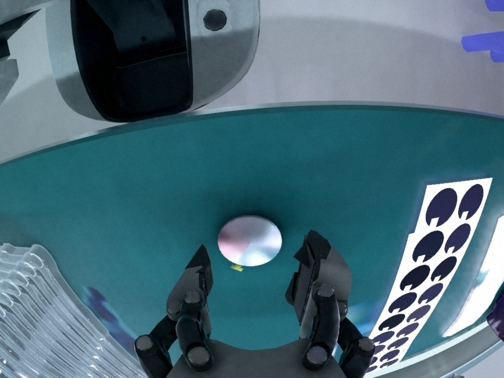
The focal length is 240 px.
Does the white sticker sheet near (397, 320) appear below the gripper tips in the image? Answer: Yes.
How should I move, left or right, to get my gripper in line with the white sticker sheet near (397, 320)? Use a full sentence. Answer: Measured against the claw, the white sticker sheet near (397, 320) lies right.
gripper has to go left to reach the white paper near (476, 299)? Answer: no
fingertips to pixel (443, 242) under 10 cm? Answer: no
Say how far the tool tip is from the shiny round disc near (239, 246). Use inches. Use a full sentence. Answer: Right now, the shiny round disc near (239, 246) is 0.5 in from the gripper tips.
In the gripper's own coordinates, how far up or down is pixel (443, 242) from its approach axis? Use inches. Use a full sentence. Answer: In the gripper's own frame, the vertical correction needed to align with pixel (443, 242) is 0.5 in down.
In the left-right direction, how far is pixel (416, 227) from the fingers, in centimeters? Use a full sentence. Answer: The side offset from the fingertips to pixel (416, 227) works out to 13.6 cm to the right.
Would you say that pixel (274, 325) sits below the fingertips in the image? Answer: Yes.
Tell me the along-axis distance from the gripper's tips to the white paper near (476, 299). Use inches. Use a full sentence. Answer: Along the gripper's pointing direction, the white paper near (476, 299) lies ahead of the fingertips by 0.3 in.
